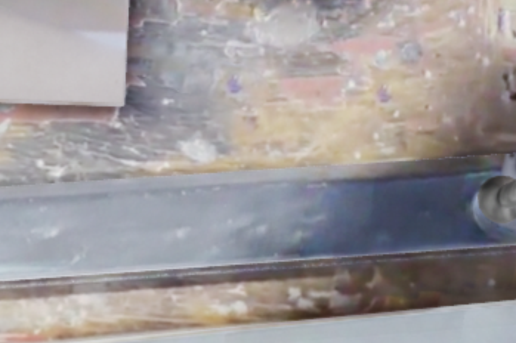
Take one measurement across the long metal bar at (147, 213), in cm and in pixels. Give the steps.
Real size ≈ 4.8 cm
Edge pixels: (145, 177), (151, 270)
Apparent size = √((151 - 145)² + (270 - 177)²) = 93 px
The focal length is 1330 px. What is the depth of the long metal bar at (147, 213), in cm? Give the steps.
Distance = focal length × real size / apparent size = 1330 × 4.8 / 93 = 68.6 cm
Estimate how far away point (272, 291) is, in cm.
70.8
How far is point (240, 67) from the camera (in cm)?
73.1
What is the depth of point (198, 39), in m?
0.733
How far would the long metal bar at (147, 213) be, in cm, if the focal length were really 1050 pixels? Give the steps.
Distance = focal length × real size / apparent size = 1050 × 4.8 / 93 = 54.2 cm
